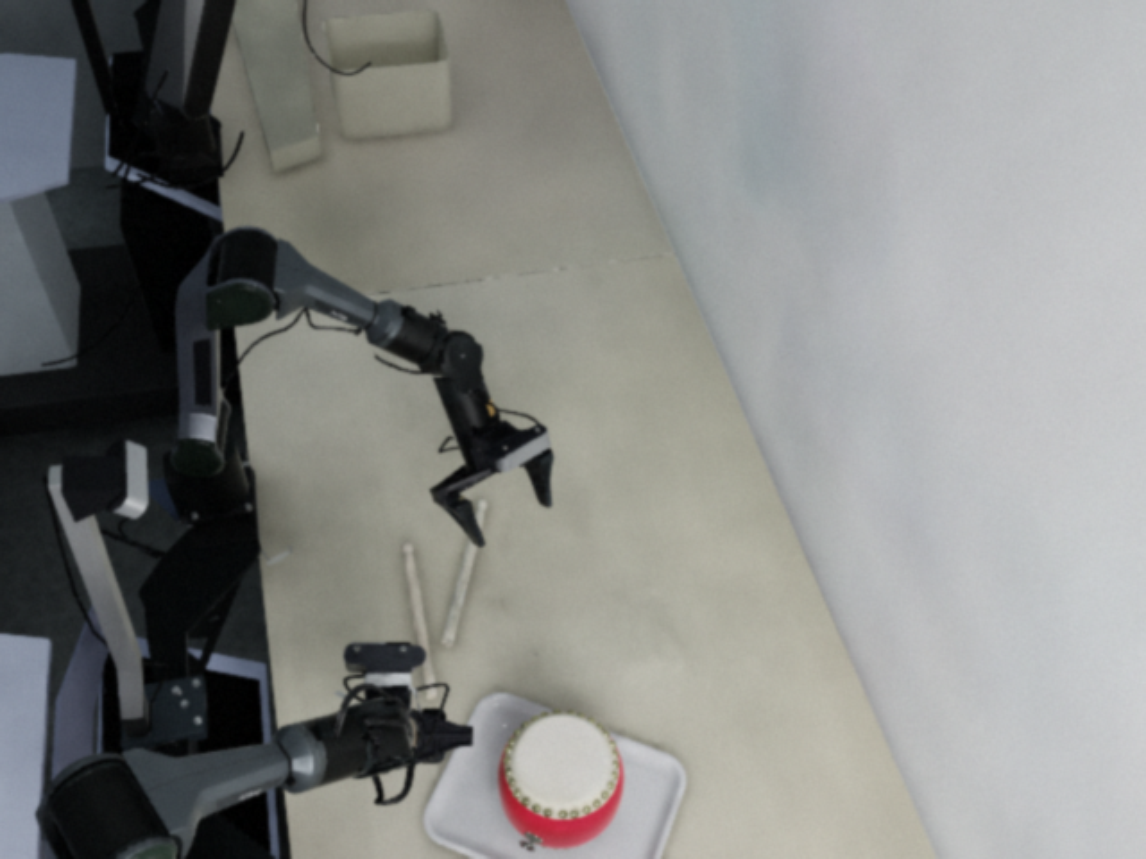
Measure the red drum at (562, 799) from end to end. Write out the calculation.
Real size ≈ 14.7 cm
Edge pixels: (557, 709), (565, 849)
Size in the image = sqrt((565 - 557)^2 + (849 - 709)^2) = 140 px
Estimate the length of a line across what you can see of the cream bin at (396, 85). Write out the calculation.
Real size ≈ 22.1 cm
Edge pixels: (383, 12), (394, 134)
Size in the image = sqrt((394 - 383)^2 + (134 - 12)^2) = 122 px
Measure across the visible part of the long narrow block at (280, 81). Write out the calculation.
Real size ≈ 10.9 cm
Edge pixels: (249, 87), (309, 76)
Size in the image = sqrt((309 - 249)^2 + (87 - 76)^2) = 61 px
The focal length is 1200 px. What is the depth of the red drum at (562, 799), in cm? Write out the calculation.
Distance = focal length * real size / size in the image = 1200 * 14.7 / 140 = 126.0 cm
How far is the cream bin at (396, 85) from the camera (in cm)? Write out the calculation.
Distance = focal length * real size / size in the image = 1200 * 22.1 / 122 = 217.4 cm
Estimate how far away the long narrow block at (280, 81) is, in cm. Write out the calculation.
Distance = focal length * real size / size in the image = 1200 * 10.9 / 61 = 214.4 cm
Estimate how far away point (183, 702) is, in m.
1.40
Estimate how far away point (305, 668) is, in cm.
146.6
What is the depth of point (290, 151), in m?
2.06
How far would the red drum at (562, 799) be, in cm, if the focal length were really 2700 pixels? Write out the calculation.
Distance = focal length * real size / size in the image = 2700 * 14.7 / 140 = 283.5 cm
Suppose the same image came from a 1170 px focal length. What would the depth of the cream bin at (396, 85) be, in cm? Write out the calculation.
Distance = focal length * real size / size in the image = 1170 * 22.1 / 122 = 211.9 cm
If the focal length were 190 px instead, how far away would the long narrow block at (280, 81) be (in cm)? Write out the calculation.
Distance = focal length * real size / size in the image = 190 * 10.9 / 61 = 34.0 cm
